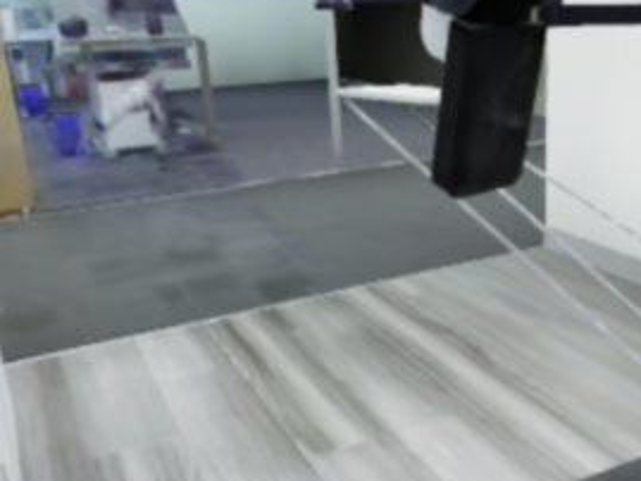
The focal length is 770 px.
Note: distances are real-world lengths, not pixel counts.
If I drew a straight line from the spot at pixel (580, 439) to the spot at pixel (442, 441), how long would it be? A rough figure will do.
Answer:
1 foot
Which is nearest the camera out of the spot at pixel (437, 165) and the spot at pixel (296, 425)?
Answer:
The spot at pixel (437, 165)
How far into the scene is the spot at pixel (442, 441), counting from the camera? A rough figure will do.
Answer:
6 feet
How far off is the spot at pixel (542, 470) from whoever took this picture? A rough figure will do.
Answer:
6 feet
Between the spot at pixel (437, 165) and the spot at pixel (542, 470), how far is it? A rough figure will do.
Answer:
6 feet
